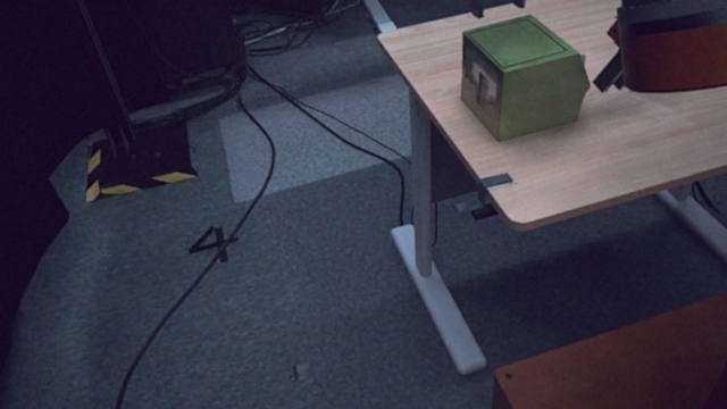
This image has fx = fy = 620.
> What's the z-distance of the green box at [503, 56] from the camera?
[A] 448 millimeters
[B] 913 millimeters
B
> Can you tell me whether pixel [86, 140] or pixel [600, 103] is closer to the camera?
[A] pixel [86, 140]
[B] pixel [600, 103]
B
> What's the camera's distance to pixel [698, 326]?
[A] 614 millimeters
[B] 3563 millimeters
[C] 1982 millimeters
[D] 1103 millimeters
D
